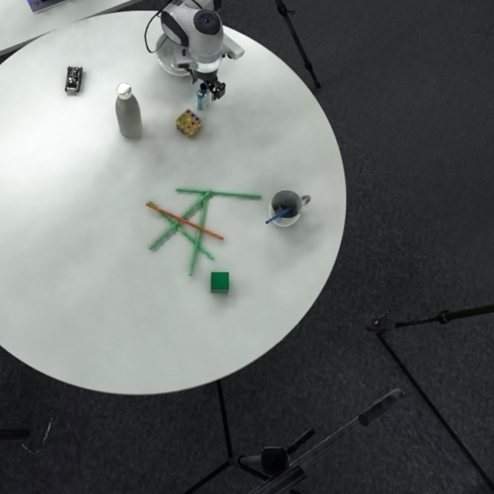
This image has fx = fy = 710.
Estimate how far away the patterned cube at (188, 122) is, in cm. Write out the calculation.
Real size ≈ 7.0 cm
Edges: (180, 131), (196, 115)
Size in pixels = sqrt((196 - 180)^2 + (131 - 115)^2) = 23 px
Depth = focal length * real size / size in pixels = 710 * 7.0 / 23 = 216.1 cm
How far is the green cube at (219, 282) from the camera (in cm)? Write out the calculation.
Real size ≈ 5.9 cm
Edges: (219, 272), (219, 293)
Size in pixels = 293 - 272 = 21 px
Depth = focal length * real size / size in pixels = 710 * 5.9 / 21 = 199.5 cm
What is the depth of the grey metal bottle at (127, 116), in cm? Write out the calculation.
Real size ≈ 6.8 cm
Edges: (116, 118), (140, 115)
Size in pixels = sqrt((140 - 116)^2 + (118 - 115)^2) = 24 px
Depth = focal length * real size / size in pixels = 710 * 6.8 / 24 = 201.2 cm
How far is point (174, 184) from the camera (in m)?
2.073
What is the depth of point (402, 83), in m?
3.062
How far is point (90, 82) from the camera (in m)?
2.175
